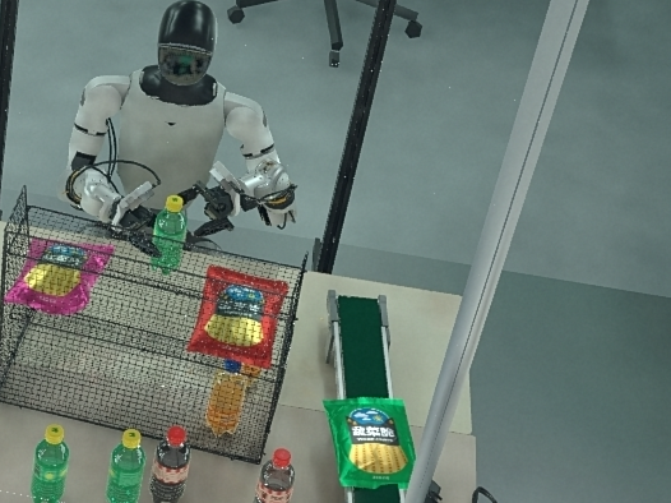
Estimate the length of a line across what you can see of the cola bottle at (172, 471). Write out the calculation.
True span ≈ 6.1 cm
Endpoints: (152, 468), (187, 474)
Span in pixels = √((187 - 152)² + (474 - 468)²) = 36 px
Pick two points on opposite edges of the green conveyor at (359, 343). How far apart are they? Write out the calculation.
True span ≈ 12.3 cm
Endpoints: (325, 345), (390, 343)
Span in pixels = √((390 - 325)² + (345 - 343)²) = 65 px
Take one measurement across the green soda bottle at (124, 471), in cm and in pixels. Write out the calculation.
True span ≈ 5.7 cm
Endpoints: (109, 469), (142, 475)
Span in pixels = √((142 - 109)² + (475 - 469)²) = 34 px
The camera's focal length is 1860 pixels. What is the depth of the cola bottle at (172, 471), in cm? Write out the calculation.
Distance from the camera = focal length · true span / span in pixels = 1860 · 6.1 / 36 = 315.2 cm
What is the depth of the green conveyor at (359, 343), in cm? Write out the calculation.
Distance from the camera = focal length · true span / span in pixels = 1860 · 12.3 / 65 = 352.0 cm
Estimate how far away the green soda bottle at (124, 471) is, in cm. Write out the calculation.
Distance from the camera = focal length · true span / span in pixels = 1860 · 5.7 / 34 = 311.8 cm
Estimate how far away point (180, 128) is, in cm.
364.4
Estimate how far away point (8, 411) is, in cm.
331.9
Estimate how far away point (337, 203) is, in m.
4.600
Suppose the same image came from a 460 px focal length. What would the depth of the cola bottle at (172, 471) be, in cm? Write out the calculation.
Distance from the camera = focal length · true span / span in pixels = 460 · 6.1 / 36 = 77.9 cm
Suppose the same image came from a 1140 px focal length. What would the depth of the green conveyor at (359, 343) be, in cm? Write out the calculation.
Distance from the camera = focal length · true span / span in pixels = 1140 · 12.3 / 65 = 215.7 cm
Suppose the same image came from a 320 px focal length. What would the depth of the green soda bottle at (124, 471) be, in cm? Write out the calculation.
Distance from the camera = focal length · true span / span in pixels = 320 · 5.7 / 34 = 53.6 cm
